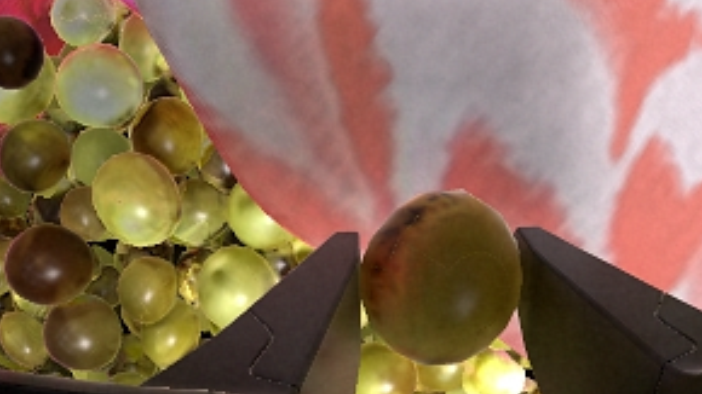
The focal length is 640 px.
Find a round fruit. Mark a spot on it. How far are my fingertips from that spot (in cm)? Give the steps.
Where the fingertips would meet: at (431, 258), depth ≈ 10.9 cm
Round fruit: at (422, 284), depth ≈ 9.0 cm
Ahead = object depth − fingertip depth = 9.0 − 10.9 = -1.9 cm
Right of the fingertips ≈ -0.2 cm
Down from the fingertips ≈ -0.1 cm
Distance = √(ahead² + right² + down²) = √((-1.9)² + (-0.2)² + (-0.1)²) = 1.9 cm
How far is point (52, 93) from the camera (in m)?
0.229
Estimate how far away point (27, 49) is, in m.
0.159
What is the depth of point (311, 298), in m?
0.077
